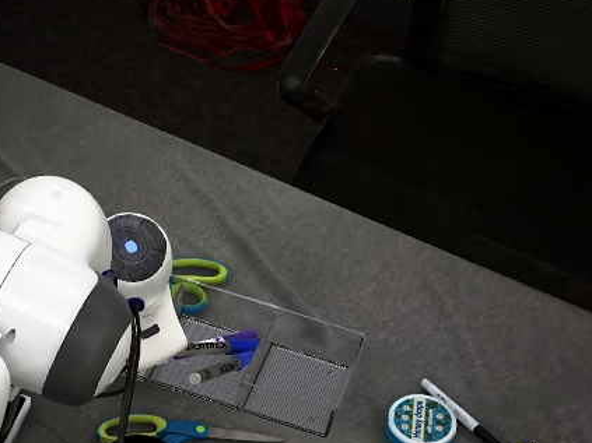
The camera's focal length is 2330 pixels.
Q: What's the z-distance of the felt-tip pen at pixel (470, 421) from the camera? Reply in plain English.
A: Roughly 2.63 m from the viewpoint.
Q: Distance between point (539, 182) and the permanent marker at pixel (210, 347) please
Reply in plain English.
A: About 0.86 m apart.
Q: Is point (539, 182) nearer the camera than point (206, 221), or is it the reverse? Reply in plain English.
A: Point (206, 221) is closest.
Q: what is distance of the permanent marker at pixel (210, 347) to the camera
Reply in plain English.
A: Roughly 2.63 m from the viewpoint.
